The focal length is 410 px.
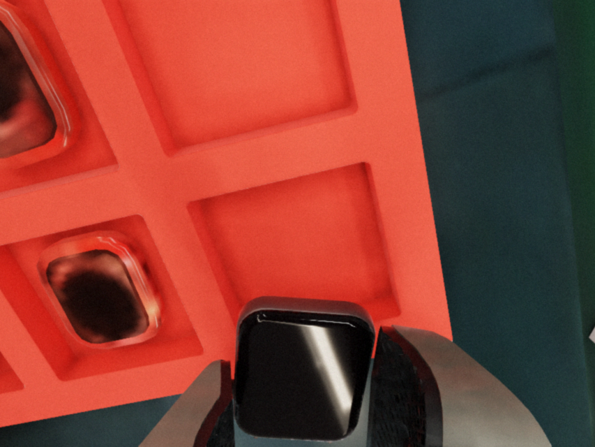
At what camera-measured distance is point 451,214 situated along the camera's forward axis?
14.1 cm

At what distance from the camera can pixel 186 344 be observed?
14.2 cm

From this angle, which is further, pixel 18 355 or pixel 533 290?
pixel 533 290

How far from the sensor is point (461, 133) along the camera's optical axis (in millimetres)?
131

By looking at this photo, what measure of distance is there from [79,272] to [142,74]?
0.06 meters

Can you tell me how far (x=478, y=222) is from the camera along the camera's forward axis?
14.3 centimetres

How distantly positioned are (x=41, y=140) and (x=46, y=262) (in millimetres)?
38

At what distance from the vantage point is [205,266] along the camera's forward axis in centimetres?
12.2

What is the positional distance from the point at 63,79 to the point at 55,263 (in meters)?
0.05

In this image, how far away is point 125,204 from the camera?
0.372 ft

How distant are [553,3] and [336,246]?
0.10 m

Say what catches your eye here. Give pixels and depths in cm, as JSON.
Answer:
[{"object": "black watch case", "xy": [288, 378], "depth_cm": 10.6}]

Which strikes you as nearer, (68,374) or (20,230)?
(20,230)

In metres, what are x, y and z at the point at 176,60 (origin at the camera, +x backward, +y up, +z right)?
(-0.110, 0.044, -0.032)

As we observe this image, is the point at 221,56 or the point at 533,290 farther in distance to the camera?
the point at 533,290

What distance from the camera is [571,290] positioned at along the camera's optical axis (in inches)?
6.07

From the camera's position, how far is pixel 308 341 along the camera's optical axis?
0.334ft

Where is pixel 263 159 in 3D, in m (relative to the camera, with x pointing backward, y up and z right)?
(-0.109, 0.017, -0.009)
